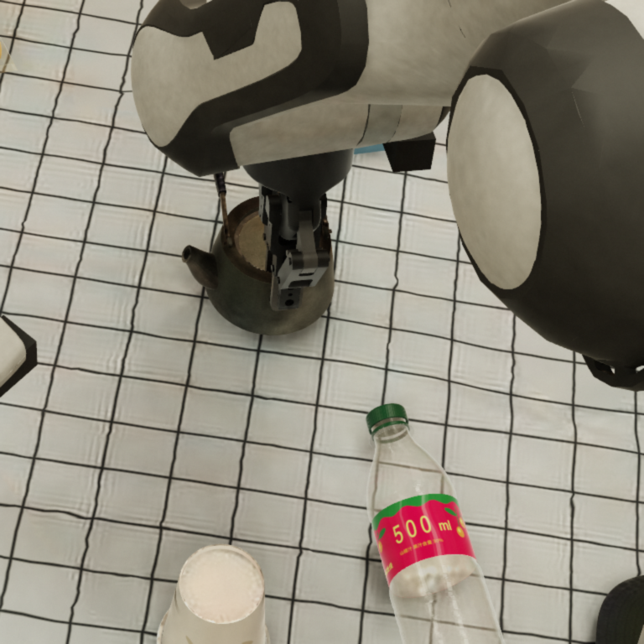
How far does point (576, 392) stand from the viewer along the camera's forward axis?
118.6 centimetres

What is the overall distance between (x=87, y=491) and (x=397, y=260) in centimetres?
30.9

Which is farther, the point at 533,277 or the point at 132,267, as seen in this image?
the point at 132,267

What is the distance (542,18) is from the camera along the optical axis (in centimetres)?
47.6

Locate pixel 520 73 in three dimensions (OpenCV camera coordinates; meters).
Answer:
(0.058, -0.073, 0.463)

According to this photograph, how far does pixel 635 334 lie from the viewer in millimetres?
469

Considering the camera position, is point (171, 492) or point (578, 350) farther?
point (171, 492)

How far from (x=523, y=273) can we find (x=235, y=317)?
680 mm

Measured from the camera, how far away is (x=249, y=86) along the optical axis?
0.74 meters

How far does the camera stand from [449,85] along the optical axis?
65.3 cm

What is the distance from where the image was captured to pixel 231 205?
1238 millimetres

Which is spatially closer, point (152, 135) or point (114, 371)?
point (152, 135)

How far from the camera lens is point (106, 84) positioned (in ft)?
4.23

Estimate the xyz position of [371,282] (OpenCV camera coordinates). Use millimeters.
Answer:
(38, -31, 1216)

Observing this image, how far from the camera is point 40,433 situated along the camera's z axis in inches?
43.59

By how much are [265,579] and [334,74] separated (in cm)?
48.8

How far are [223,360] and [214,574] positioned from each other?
0.725ft
